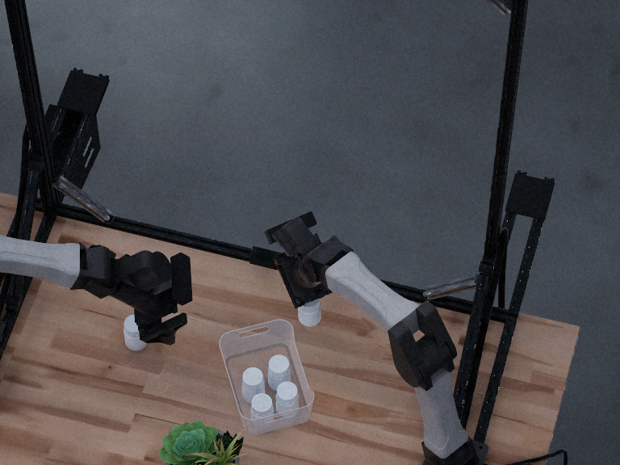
I need to know: is pixel (521, 447) nearer the camera than pixel (362, 175) is?
yes
Depth check: which is nearer the camera, pixel (319, 161) or pixel (69, 140)?
pixel (69, 140)
Is the succulent plant near (211, 444) nearer than 600 centimetres to the camera or not?
yes
Given 600 centimetres, is pixel (323, 350) nearer the camera than that?
yes
